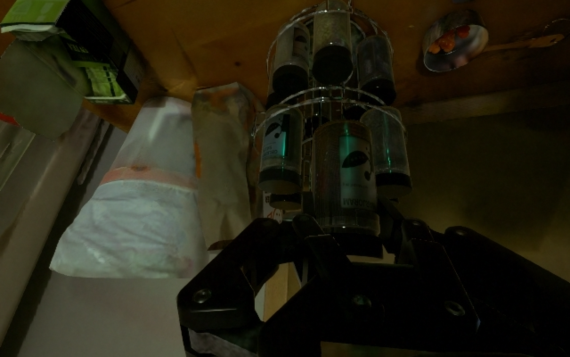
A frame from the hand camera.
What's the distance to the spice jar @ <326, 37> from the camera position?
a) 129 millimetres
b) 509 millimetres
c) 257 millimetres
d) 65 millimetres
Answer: c
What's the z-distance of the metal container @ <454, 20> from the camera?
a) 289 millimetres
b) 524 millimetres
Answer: a
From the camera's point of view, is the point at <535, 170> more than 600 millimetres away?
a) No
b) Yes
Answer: a
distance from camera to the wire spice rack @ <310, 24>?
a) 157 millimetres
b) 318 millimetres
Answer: b
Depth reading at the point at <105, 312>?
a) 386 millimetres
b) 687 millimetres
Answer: b
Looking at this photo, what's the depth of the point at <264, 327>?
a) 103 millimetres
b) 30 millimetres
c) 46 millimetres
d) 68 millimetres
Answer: d
